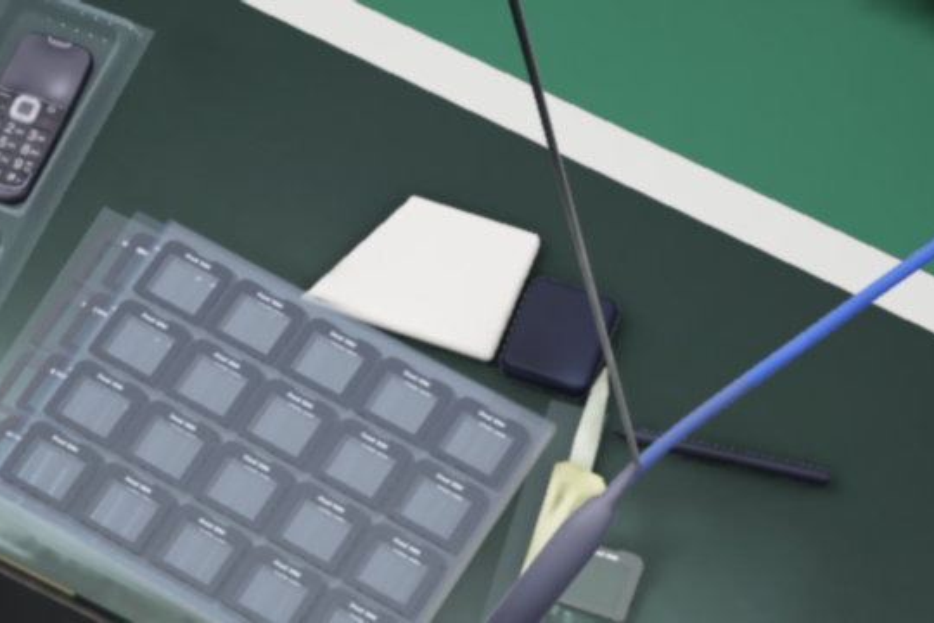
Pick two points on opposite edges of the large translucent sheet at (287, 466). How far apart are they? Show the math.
Real span ~ 28.2 cm
Edges: (74, 345), (459, 563)
Span in pixels = sqrt((459 - 74)**2 + (563 - 345)**2) = 442 px
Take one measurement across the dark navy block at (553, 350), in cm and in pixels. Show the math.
Real span ~ 7.0 cm
Edges: (541, 389), (575, 285)
Span in pixels = sqrt((575 - 541)**2 + (389 - 285)**2) = 109 px
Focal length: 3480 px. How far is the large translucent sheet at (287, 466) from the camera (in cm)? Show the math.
Distance = focal length * real span / span in pixels = 3480 * 28.2 / 442 = 222.0 cm
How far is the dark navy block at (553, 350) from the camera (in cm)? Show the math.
Distance = focal length * real span / span in pixels = 3480 * 7.0 / 109 = 223.5 cm
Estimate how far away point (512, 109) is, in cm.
224.6
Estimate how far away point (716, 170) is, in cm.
222.2
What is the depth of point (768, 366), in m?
1.883
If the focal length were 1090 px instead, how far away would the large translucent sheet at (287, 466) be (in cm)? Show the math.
Distance = focal length * real span / span in pixels = 1090 * 28.2 / 442 = 69.5 cm
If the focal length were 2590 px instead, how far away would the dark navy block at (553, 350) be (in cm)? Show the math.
Distance = focal length * real span / span in pixels = 2590 * 7.0 / 109 = 166.3 cm
